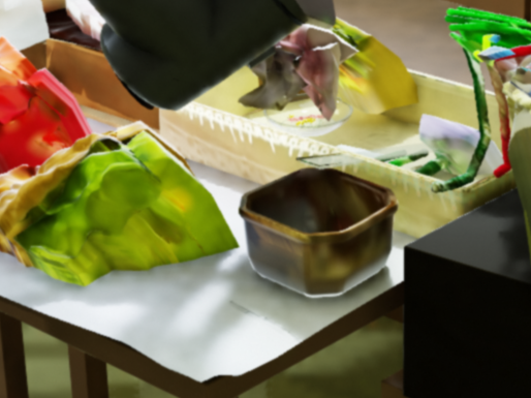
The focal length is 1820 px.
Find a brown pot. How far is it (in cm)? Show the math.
Position in the image: (295, 238)
Edges: (242, 220), (392, 244)
Apparent size = √((392 − 242)² + (244 − 220)²) = 152 px
True size ≈ 13.4 cm
Distance = focal length × true size ÷ apparent size = 1820 × 13.4 ÷ 152 = 160.4 cm
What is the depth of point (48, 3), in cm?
203.5
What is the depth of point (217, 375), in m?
1.493
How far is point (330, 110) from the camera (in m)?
1.640
